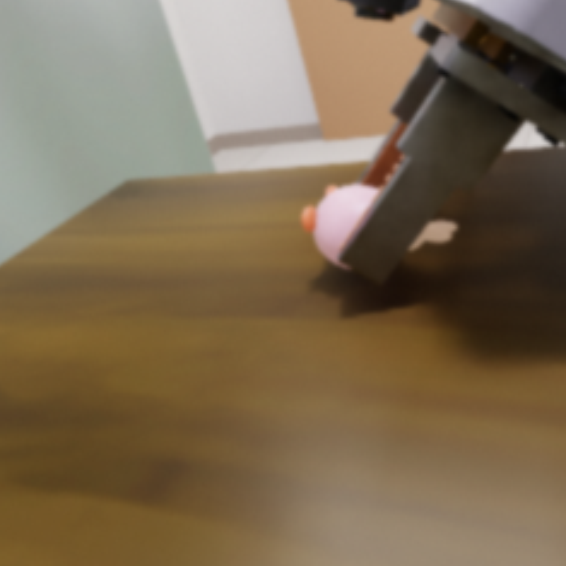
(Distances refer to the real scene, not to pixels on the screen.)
Please compute the straight-line distance between point (x=475, y=133) and point (x=126, y=545). -> 12.8cm.
Please compute the straight-line distance between point (x=490, y=295) and point (x=131, y=376). -> 11.4cm.
Please compute the straight-line distance between point (x=417, y=340) and point (x=191, y=535). -> 7.5cm.
How far is point (x=417, y=340) beyond point (x=126, y=545) as seen from the camera? -> 2.7cm.
Tell me the distance from the viewpoint to point (x=475, y=133). -> 15.7cm.
Would you say point (x=490, y=295) lies more than 44cm from where the camera is? -> Nope.
